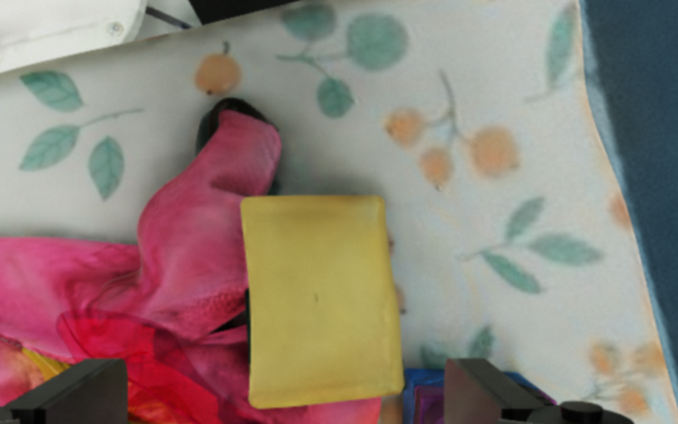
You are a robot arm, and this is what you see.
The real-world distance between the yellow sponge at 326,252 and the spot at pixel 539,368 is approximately 14.5 cm.
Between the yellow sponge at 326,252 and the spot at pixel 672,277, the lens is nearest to the yellow sponge at 326,252.
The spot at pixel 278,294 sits 29.5 cm from the camera.
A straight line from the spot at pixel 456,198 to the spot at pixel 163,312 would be 16.8 cm long.
